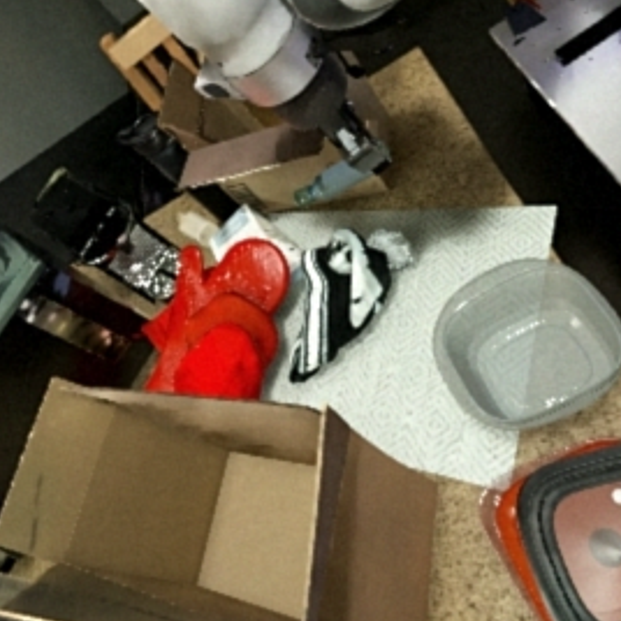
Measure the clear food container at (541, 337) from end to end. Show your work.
Real size ~ 18.4 cm
Opposite edges: (445, 384), (606, 303)
Apparent size = sqrt((606 - 445)**2 + (384 - 303)**2) = 180 px
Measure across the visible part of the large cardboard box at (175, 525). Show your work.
Real size ~ 44.6 cm
Opposite edges: (2, 510), (432, 548)
Apparent size = sqrt((432 - 2)**2 + (548 - 510)**2) = 432 px
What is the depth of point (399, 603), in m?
0.600
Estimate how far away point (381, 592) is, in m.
0.570
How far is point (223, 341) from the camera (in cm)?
84.1
